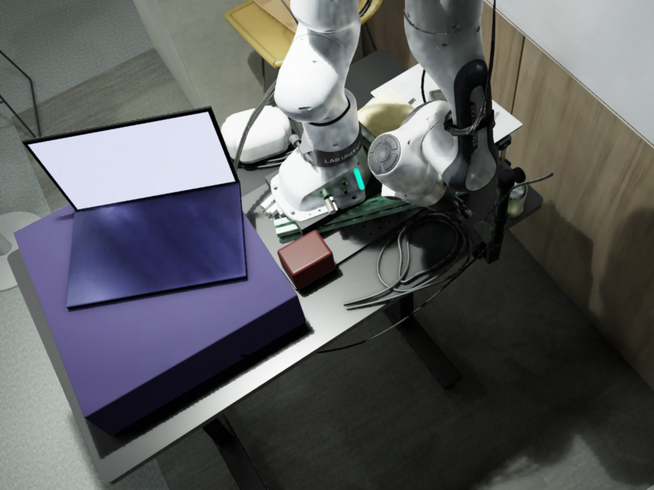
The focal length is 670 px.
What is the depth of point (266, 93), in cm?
135.1
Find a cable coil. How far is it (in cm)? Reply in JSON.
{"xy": [461, 227], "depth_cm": 142.8}
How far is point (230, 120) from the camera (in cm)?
153.7
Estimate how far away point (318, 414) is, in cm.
224.8
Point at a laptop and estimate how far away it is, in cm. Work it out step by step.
Location: (174, 179)
Edges: (123, 121), (155, 294)
Size in the image = √((155 − 123)² + (294 − 121)²) = 176 px
Real size ≈ 33.1 cm
Depth = focal length × real size / size in the image = 670 × 33.1 / 176 = 126.0 cm
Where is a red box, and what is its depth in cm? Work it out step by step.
Location: (305, 267)
Edges: (285, 271), (328, 247)
Size in the image = √((328 − 285)² + (271 − 247)²) = 49 px
Real size ≈ 10.3 cm
Depth = focal length × real size / size in the image = 670 × 10.3 / 49 = 140.8 cm
